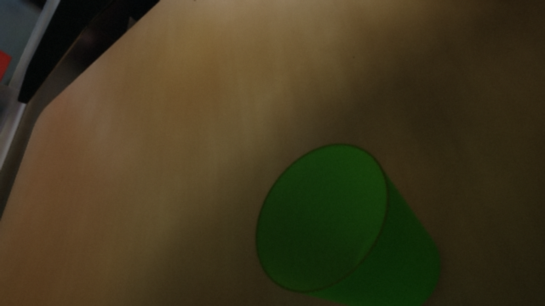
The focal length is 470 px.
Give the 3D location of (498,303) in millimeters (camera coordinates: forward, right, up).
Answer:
(232, 111, -74)

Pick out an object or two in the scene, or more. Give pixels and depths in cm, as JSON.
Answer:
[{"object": "green plastic cup", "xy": [306, 240], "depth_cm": 26.9}]

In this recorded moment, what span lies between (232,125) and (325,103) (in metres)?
0.11

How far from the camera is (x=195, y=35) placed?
0.64 metres

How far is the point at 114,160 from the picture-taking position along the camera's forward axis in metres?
0.61

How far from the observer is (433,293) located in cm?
25.5

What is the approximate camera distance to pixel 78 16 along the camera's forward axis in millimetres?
183

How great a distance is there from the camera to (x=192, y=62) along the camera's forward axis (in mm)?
601

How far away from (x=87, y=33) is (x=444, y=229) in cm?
110.8

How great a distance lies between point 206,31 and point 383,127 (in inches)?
14.07

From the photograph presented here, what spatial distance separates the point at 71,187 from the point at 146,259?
0.882ft

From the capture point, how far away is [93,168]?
641 millimetres

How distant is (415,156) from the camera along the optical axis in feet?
1.01

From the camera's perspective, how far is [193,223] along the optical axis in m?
0.43

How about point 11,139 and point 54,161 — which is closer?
point 54,161

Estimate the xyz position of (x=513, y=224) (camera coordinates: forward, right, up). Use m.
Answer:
(0.246, 0.125, -0.037)

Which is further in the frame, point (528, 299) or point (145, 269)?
point (145, 269)

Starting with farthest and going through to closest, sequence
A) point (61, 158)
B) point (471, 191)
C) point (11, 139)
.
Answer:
point (11, 139) → point (61, 158) → point (471, 191)
